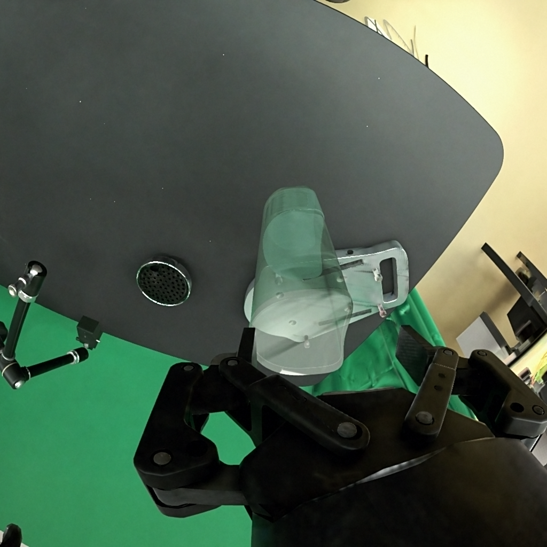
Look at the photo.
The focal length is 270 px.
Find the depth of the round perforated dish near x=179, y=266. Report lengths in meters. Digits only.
0.386
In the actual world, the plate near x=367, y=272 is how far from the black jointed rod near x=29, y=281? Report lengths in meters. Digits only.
0.473
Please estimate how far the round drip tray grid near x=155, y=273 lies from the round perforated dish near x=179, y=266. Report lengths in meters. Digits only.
0.043
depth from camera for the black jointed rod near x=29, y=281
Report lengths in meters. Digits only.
0.238
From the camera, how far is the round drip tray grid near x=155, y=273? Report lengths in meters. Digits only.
0.387
